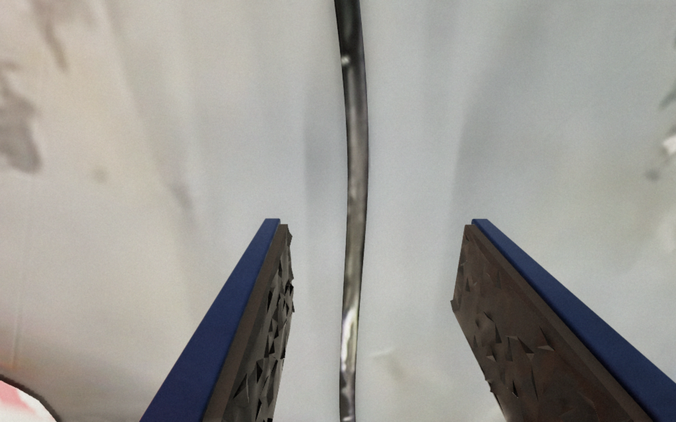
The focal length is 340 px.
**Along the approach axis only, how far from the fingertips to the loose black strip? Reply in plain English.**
About 1.2 inches, forward only.

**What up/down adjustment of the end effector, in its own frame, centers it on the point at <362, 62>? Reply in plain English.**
The up/down offset of the point at <362, 62> from the tool axis, in the gripper frame, is 1.9 inches up.

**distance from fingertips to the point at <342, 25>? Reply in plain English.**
I estimate 2.6 inches.

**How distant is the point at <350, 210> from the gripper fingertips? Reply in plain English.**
The fingertips are 1.2 inches from the point at <350, 210>.

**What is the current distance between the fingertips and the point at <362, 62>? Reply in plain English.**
Roughly 2.3 inches.

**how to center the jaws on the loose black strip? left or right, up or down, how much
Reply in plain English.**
Just 0.1 inches left and 1.3 inches up.

